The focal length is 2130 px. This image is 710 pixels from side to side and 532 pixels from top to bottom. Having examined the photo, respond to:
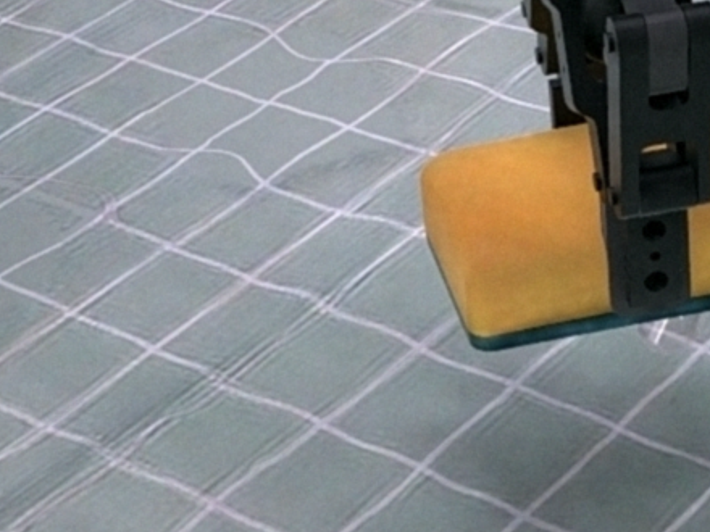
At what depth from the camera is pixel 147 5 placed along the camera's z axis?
0.917 m

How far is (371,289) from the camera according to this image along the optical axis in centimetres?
70.8

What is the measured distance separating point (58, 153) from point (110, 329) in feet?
0.420

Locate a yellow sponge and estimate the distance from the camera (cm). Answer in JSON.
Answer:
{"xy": [517, 263], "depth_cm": 56.3}

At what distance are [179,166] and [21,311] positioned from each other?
4.02 inches

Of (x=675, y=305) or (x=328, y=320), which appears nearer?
(x=675, y=305)

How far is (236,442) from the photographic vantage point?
0.650m

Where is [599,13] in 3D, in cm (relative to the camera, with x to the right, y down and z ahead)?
(6.0, -6.2, 52.4)

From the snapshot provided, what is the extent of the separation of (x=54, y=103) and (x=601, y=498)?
1.084ft

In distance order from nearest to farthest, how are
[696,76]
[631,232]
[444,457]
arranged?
[696,76], [631,232], [444,457]

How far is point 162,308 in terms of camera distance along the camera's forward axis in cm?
71.9

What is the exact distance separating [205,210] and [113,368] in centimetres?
9.8

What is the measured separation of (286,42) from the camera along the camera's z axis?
871 mm

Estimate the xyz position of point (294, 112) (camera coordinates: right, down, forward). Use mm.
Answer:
(-23, -59, 822)

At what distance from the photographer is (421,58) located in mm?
842

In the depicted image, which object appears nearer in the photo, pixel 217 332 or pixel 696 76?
pixel 696 76

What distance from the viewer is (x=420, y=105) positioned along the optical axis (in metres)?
0.811

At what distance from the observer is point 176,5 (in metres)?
0.915
